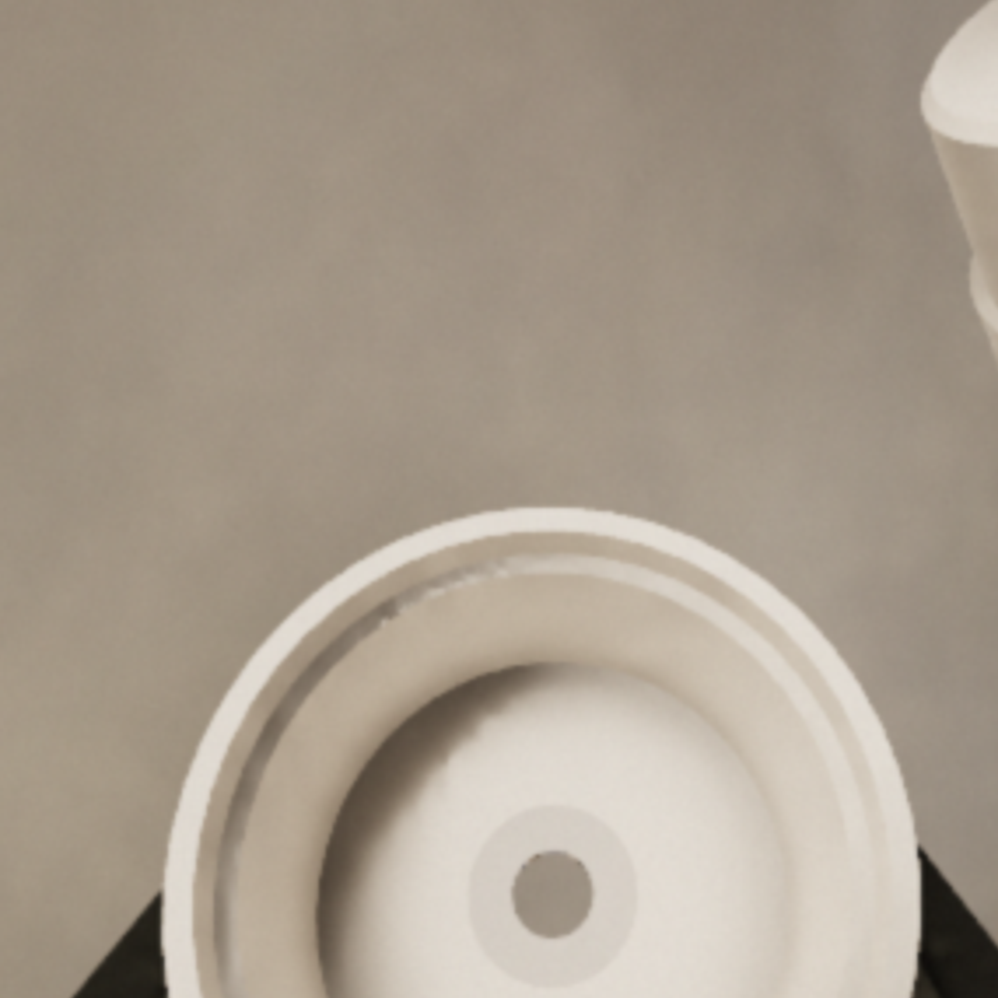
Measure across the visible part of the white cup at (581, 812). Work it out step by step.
True span ~ 5.0 cm
Edge pixels: (178, 812), (910, 812)
Span in pixels = 910 - 178 = 732 px
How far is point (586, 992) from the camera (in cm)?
9.8
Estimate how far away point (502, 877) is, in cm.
10.2
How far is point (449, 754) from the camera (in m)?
0.107
